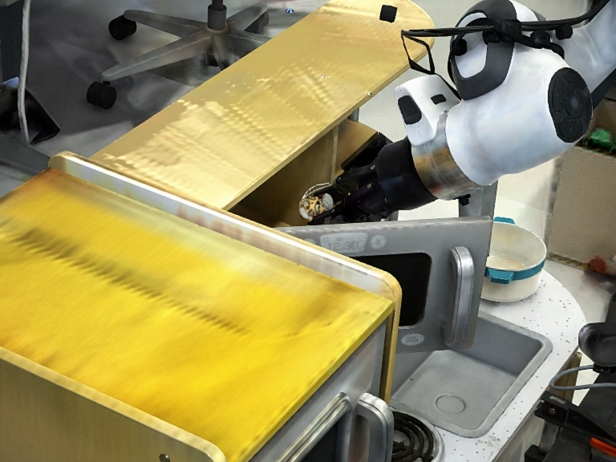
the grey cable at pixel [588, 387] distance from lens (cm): 160
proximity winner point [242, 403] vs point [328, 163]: point [242, 403]
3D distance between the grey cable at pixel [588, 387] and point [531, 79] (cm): 39
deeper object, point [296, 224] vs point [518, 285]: point [518, 285]
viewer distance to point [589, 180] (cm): 305
